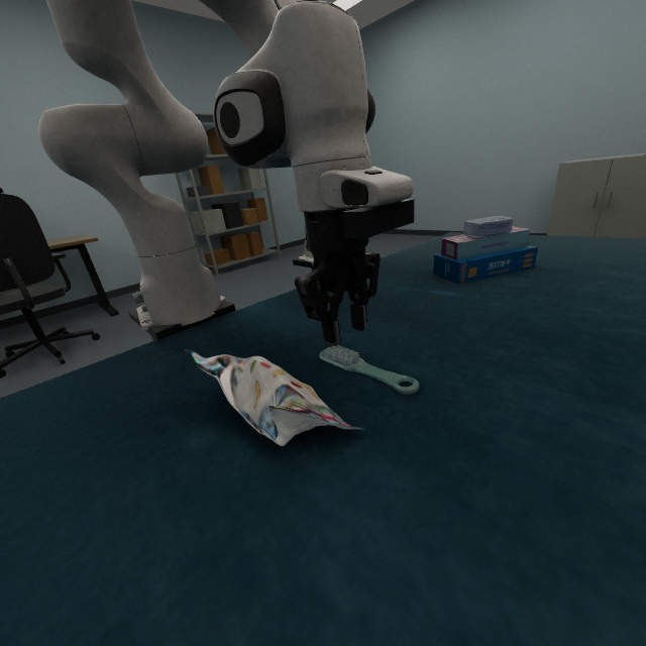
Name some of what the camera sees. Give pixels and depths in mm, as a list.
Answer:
- pink floral box [472,245]: 697 mm
- white snack bag [263,397]: 321 mm
- light green brush [341,358]: 443 mm
- long blue snack box [471,267]: 693 mm
- translucent plastic container [501,225]: 692 mm

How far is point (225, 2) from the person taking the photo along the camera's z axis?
38.1cm

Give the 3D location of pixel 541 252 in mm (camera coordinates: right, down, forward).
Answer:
(586, -188, 844)

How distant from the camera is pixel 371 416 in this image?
35.1cm

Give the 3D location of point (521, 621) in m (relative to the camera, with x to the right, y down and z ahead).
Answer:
(0.115, 0.174, 0.183)

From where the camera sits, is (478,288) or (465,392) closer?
(465,392)

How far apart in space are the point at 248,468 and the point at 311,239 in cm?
25.2

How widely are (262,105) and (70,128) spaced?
0.373 m

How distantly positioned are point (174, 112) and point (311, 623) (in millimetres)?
689

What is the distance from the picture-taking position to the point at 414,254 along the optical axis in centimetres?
97.8

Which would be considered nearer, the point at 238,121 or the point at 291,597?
the point at 291,597

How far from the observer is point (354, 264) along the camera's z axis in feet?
1.289

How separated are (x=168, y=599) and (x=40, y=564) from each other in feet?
0.386

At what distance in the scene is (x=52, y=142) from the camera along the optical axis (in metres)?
0.475

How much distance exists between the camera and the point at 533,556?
212 millimetres

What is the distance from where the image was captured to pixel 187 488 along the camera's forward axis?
0.293 m

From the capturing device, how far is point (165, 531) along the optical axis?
0.257 metres

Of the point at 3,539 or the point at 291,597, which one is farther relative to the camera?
the point at 3,539
